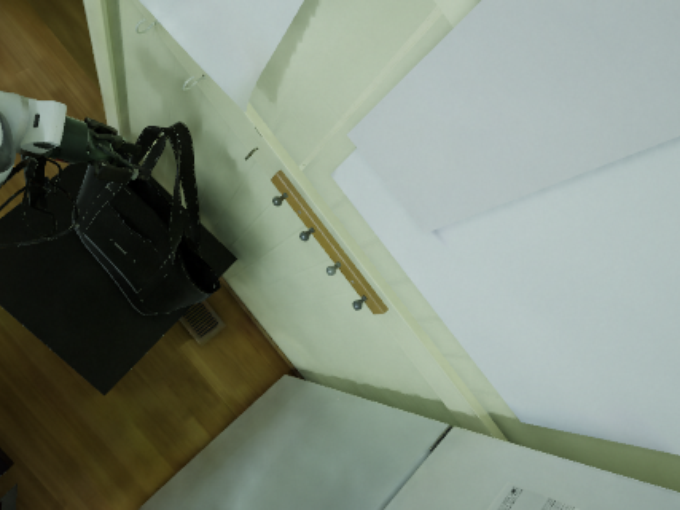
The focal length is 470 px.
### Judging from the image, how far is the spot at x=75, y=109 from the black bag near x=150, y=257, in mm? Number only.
986

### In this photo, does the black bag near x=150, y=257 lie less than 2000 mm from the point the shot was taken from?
Yes

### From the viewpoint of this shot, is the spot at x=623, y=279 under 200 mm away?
No

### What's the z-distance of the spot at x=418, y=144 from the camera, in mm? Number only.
534

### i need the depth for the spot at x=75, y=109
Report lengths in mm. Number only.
1787

